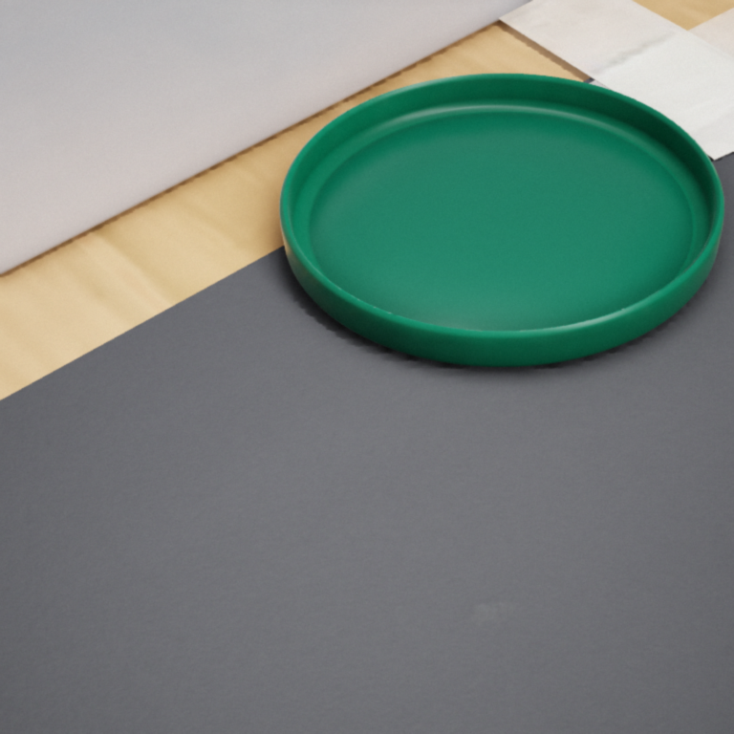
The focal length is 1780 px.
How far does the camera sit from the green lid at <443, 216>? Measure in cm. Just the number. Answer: 35.3
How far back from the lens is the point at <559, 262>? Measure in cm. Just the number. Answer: 34.1
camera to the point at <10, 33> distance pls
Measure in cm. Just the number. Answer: 32.6
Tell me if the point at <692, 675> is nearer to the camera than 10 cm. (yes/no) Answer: no
